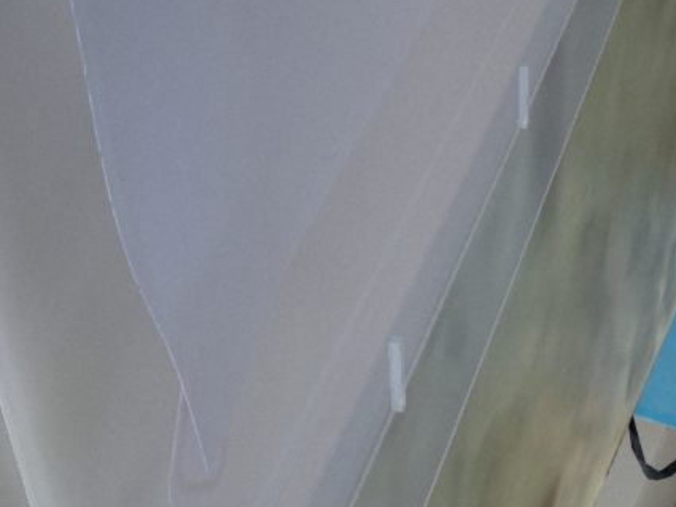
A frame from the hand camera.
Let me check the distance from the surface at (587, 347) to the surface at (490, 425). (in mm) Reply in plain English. Roughly 93 millimeters in a straight line.
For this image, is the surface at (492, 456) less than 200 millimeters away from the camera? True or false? False.
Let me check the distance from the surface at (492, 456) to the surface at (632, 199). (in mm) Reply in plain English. roughly 122 millimeters
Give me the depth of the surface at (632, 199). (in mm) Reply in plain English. About 456 millimeters.
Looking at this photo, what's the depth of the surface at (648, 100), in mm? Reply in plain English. About 442 millimeters from the camera.
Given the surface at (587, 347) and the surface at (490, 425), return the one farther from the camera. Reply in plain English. The surface at (587, 347) lies farther out.
